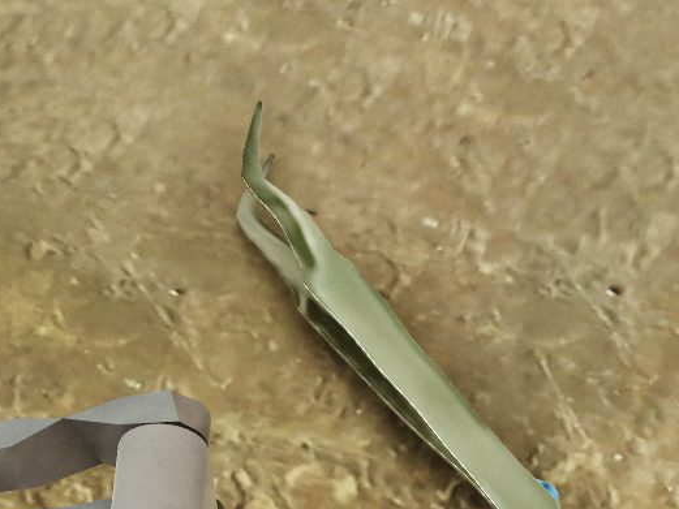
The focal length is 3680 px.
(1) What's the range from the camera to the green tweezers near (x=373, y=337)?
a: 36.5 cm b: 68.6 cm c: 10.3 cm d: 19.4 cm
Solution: b
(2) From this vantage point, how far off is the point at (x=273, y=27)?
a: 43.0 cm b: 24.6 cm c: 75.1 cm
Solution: c
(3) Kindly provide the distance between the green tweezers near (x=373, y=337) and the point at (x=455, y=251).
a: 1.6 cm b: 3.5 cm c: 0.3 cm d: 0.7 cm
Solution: b
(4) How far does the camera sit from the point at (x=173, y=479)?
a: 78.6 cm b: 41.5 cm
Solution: b
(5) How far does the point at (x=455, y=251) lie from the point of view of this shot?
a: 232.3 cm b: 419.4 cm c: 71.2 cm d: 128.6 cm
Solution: c
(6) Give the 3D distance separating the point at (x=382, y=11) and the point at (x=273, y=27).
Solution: 2.3 cm
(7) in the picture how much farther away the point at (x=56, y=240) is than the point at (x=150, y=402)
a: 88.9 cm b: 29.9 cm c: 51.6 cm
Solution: b
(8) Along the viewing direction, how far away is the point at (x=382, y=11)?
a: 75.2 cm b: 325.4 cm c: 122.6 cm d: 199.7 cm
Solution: a
